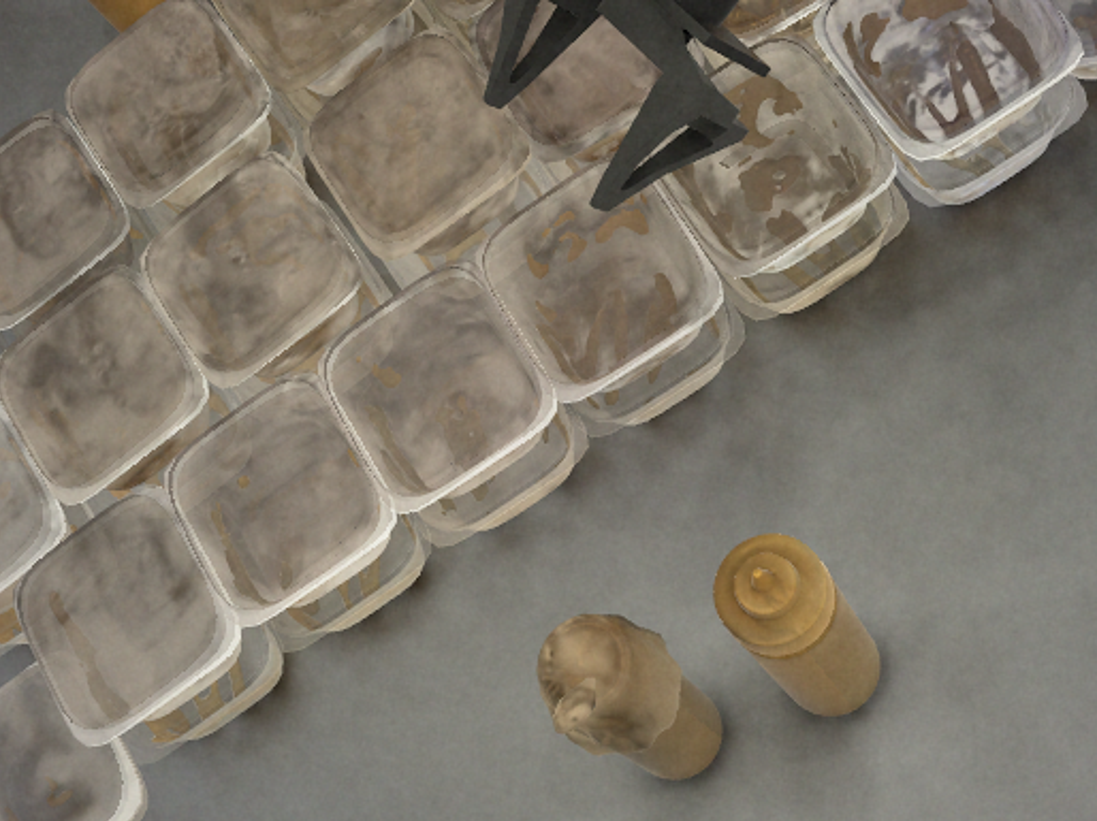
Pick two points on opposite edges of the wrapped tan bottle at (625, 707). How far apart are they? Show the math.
Physical span ≈ 6.8 cm
Edge pixels: (603, 754), (660, 633)
Apparent span = √((660 - 603)² + (754 - 633)²) = 134 px
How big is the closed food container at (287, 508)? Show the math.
Physical span ≈ 12.0 cm
Edge pixels: (228, 414), (329, 590)
Apparent span = √((329 - 228)² + (590 - 414)²) = 203 px
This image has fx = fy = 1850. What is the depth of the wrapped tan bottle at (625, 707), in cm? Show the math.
Distance = focal length · physical span / apparent span = 1850 · 6.8 / 134 = 93.9 cm
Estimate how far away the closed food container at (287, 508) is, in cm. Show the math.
Distance = focal length · physical span / apparent span = 1850 · 12.0 / 203 = 109.4 cm
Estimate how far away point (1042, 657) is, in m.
1.032
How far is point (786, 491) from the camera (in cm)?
110.8
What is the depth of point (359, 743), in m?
1.131
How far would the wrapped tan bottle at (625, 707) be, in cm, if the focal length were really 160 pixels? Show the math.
Distance = focal length · physical span / apparent span = 160 · 6.8 / 134 = 8.1 cm
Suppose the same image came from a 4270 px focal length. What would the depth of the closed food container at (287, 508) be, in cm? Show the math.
Distance = focal length · physical span / apparent span = 4270 · 12.0 / 203 = 252.4 cm
